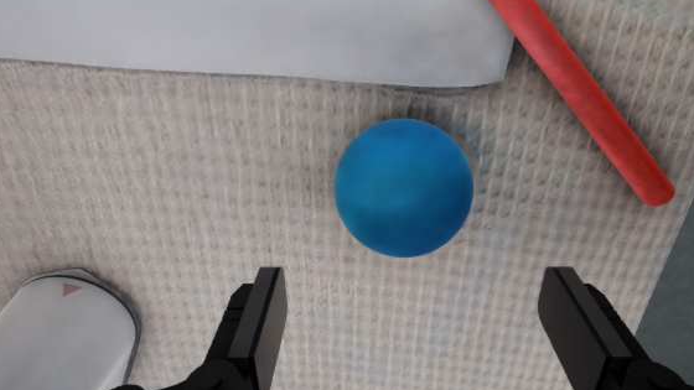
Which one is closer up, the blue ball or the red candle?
the blue ball
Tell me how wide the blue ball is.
about 0.060 metres
